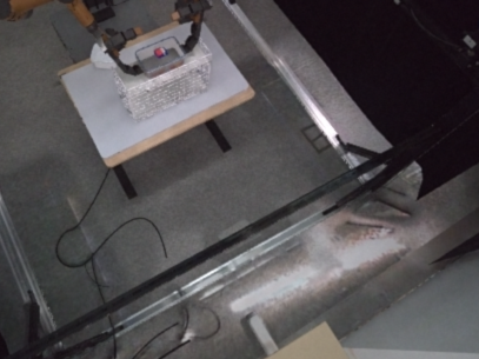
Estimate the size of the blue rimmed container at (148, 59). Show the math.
Physical size ≈ 20.2 cm
Edge pixels: (137, 65), (182, 47)
Size in pixels = sqrt((182 - 137)^2 + (65 - 47)^2) = 48 px
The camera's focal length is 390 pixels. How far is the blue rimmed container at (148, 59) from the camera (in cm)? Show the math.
Depth = focal length * physical size / size in pixels = 390 * 20.2 / 48 = 164.1 cm
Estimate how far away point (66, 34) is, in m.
2.275
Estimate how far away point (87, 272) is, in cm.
216.9
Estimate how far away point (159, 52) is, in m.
1.605
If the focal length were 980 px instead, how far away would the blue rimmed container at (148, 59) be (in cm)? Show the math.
Depth = focal length * physical size / size in pixels = 980 * 20.2 / 48 = 412.4 cm
